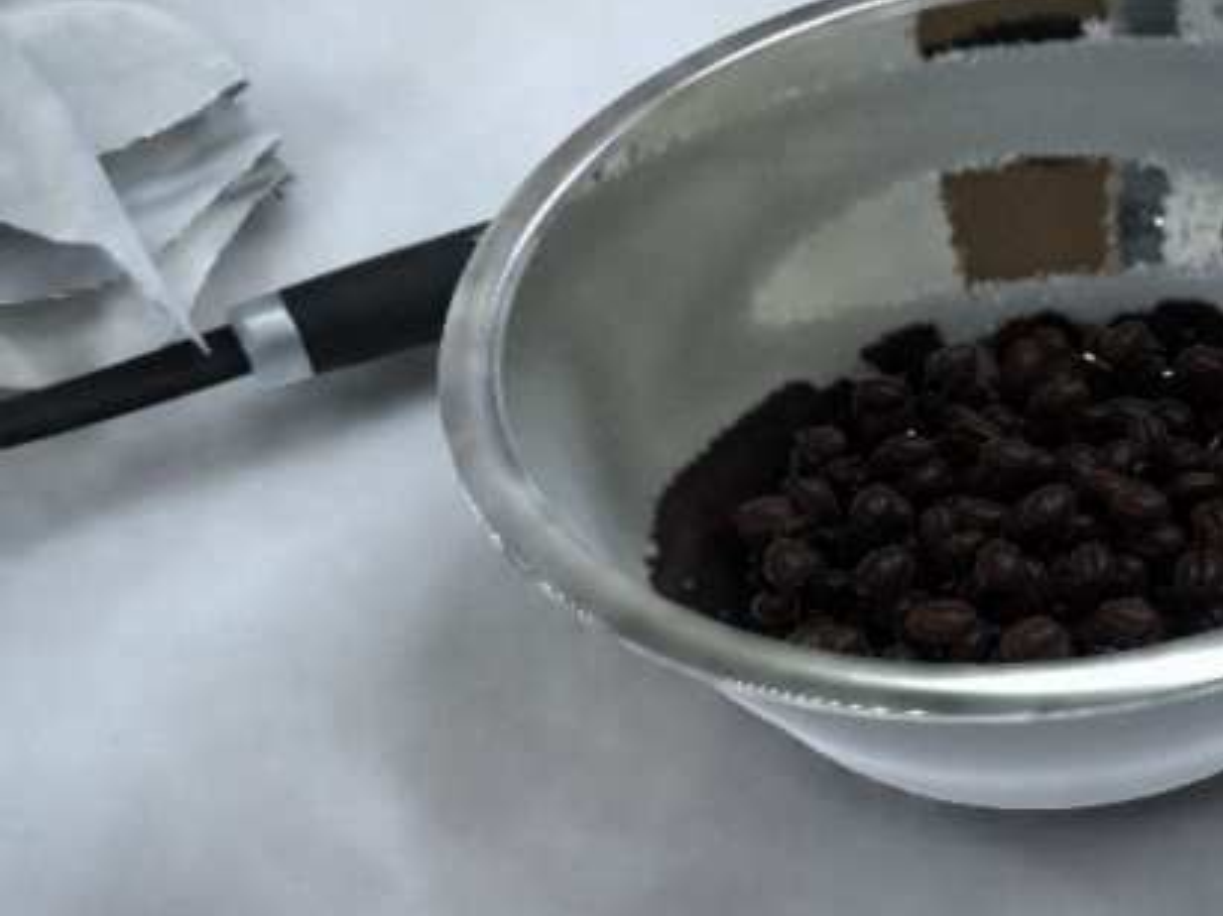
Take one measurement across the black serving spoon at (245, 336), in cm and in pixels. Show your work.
Physical size ≈ 1.9 cm
Endpoints: (235, 303), (262, 389)
Size in the image = sqrt((262 - 235)^2 + (389 - 303)^2) = 90 px
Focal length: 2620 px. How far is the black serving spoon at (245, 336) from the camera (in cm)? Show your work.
Distance = focal length * physical size / size in the image = 2620 * 1.9 / 90 = 55.3 cm
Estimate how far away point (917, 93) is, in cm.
51.3
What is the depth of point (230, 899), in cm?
46.7
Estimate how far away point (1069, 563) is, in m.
0.474
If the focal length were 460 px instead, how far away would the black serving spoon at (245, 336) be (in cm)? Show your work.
Distance = focal length * physical size / size in the image = 460 * 1.9 / 90 = 9.7 cm
